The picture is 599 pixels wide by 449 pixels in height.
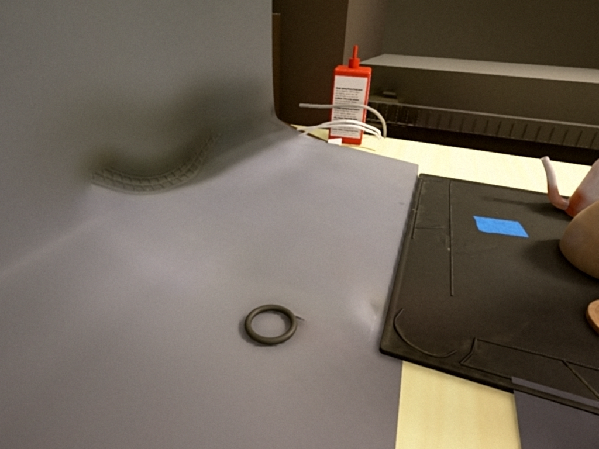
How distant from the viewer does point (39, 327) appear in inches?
9.54

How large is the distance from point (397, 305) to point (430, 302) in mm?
27

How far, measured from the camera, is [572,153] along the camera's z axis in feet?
2.278

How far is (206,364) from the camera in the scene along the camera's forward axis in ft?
0.761

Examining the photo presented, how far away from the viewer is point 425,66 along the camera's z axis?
75.7 cm

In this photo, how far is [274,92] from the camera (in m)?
0.772

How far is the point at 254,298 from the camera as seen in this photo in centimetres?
28.9

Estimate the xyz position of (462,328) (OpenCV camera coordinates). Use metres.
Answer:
(0.118, 0.076, 0.265)

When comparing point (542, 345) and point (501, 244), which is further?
point (501, 244)

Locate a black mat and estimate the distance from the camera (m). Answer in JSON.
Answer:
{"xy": [485, 284], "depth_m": 0.313}

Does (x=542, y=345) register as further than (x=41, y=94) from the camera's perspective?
No

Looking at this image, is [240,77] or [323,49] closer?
[240,77]

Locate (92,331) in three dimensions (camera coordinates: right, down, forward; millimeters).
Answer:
(-141, 73, 249)

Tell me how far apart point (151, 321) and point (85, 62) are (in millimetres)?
222

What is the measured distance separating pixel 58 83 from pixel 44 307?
0.563 feet

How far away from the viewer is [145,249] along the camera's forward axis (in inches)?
12.92

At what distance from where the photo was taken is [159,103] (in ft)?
1.319

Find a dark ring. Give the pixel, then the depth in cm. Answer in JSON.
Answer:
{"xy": [293, 319], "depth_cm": 26.4}

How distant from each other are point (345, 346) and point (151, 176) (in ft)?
0.921

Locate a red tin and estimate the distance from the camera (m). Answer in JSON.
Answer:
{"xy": [355, 83], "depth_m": 0.613}
